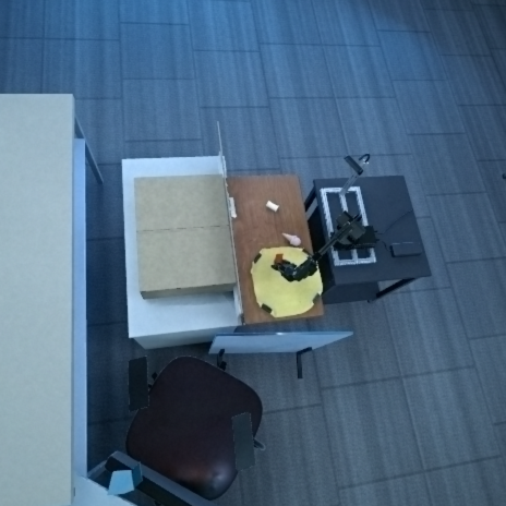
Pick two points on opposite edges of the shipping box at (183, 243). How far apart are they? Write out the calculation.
Physical span ≈ 51.7 cm
Edge pixels: (177, 175), (188, 295)
Span in pixels = √((188 - 177)² + (295 - 175)²) = 121 px
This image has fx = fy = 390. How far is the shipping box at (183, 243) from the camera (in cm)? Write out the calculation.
Depth = focal length · physical span / span in pixels = 390 · 51.7 / 121 = 166.6 cm
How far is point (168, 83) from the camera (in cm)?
271.8
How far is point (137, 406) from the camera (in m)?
1.48
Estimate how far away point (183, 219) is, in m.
1.64
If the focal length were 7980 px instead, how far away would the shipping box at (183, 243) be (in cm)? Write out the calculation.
Depth = focal length · physical span / span in pixels = 7980 · 51.7 / 121 = 3409.6 cm
